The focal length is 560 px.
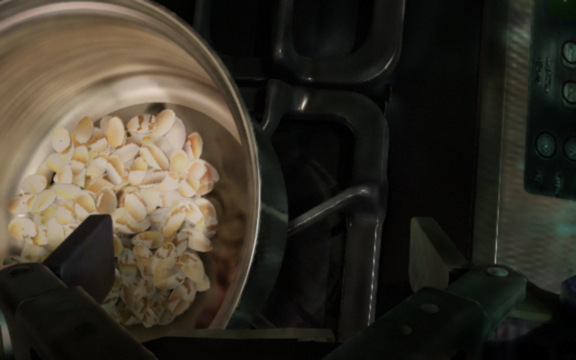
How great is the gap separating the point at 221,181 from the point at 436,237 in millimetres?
172

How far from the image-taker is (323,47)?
358mm

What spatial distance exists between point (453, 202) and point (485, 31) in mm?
104

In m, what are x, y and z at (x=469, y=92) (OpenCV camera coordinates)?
(0.108, -0.052, 0.333)

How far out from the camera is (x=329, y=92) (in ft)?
1.064

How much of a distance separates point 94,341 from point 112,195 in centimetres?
22.9

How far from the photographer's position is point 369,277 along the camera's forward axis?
0.994 feet

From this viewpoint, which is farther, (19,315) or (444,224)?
(444,224)

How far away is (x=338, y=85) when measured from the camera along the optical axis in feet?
1.080

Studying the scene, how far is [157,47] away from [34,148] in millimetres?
111

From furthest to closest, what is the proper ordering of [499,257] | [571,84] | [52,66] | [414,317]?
[571,84] > [499,257] > [52,66] > [414,317]

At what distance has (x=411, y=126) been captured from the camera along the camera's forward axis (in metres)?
0.337

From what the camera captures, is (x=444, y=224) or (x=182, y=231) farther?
(x=444, y=224)

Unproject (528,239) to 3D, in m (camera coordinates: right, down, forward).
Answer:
(0.138, 0.034, 0.320)

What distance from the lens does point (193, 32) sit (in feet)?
0.697

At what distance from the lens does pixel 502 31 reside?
1.087 ft

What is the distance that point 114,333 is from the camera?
8.7cm
